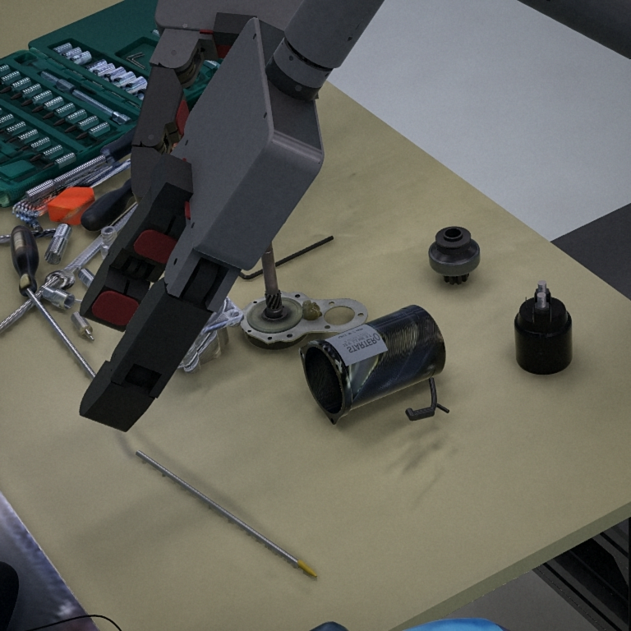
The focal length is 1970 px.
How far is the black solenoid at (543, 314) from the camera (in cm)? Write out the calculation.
Real span ≈ 8.5 cm
Edge pixels: (543, 280), (543, 374)
Apparent span = 374 - 280 = 94 px
Depth = focal length * real span / apparent span = 1970 * 8.5 / 94 = 178.1 cm
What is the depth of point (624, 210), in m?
2.509
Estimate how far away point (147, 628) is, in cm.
157.5
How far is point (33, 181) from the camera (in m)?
2.085
